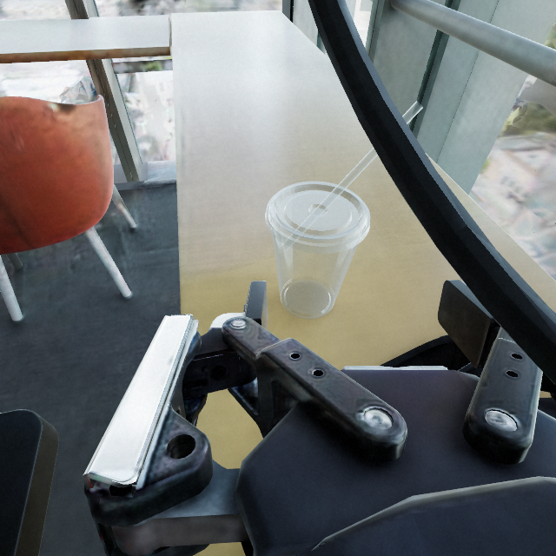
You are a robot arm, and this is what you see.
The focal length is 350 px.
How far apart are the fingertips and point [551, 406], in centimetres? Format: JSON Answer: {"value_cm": 24.5}
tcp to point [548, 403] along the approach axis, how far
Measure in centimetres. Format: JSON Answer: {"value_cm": 7.3}
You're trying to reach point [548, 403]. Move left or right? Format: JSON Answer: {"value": "right"}
